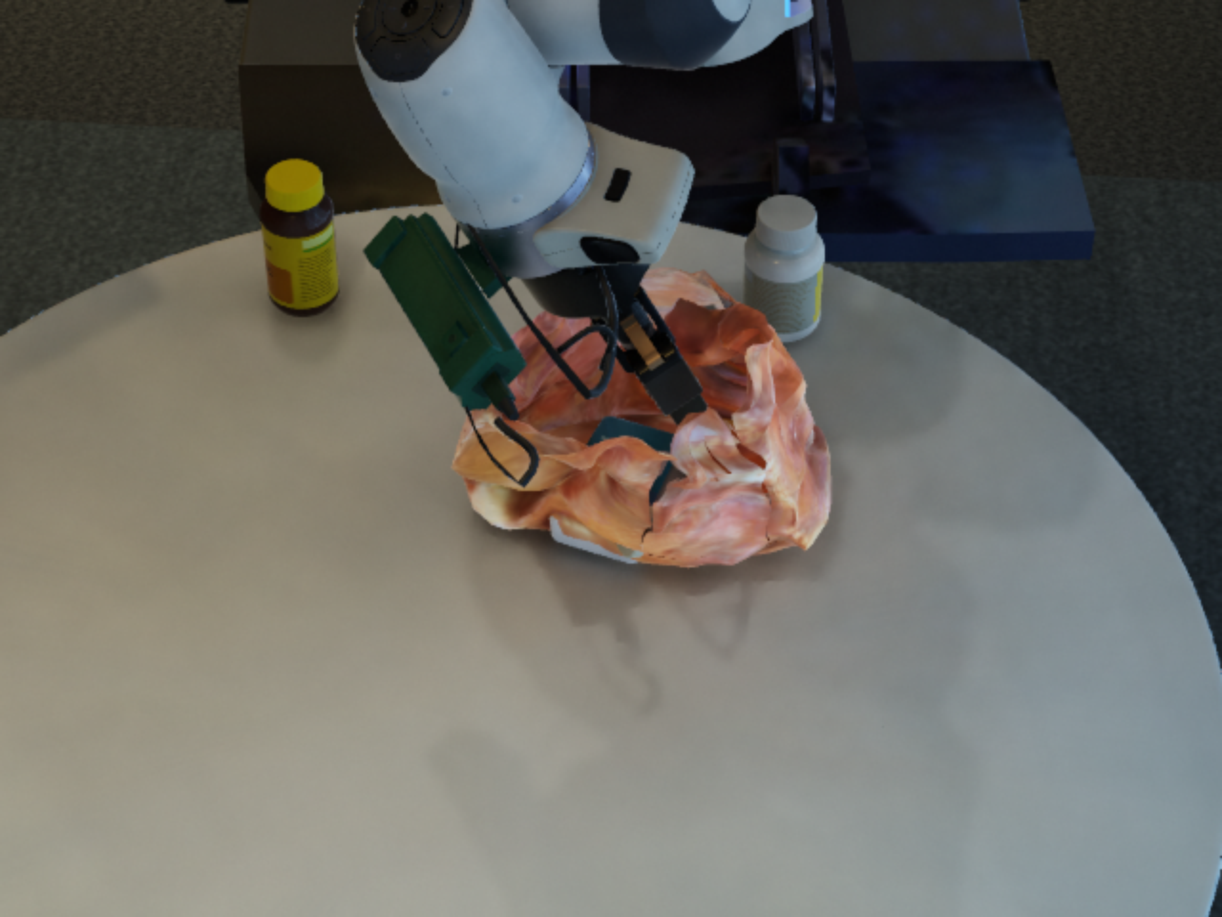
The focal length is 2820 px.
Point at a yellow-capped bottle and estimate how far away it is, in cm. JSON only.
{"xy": [308, 274], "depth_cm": 192.8}
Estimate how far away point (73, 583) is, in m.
1.777
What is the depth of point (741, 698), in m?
1.711
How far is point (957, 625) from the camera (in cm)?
175.4
